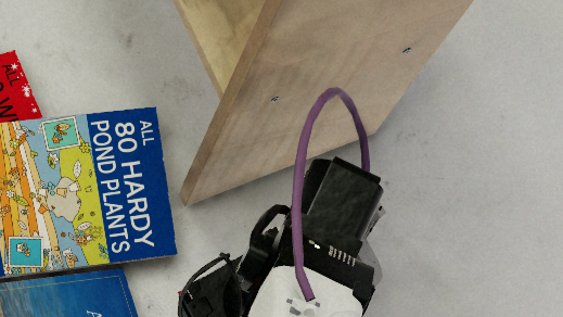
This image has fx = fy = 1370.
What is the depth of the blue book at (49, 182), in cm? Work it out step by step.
Actual size: about 13.1 cm
Edges: (41, 118), (61, 271)
Size in the image = sqrt((61 - 41)^2 + (271 - 118)^2) = 154 px
Depth = focal length * actual size / size in the image = 1370 * 13.1 / 154 = 116.5 cm
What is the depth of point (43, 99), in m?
1.234
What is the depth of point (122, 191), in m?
1.170
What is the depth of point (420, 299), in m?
1.215
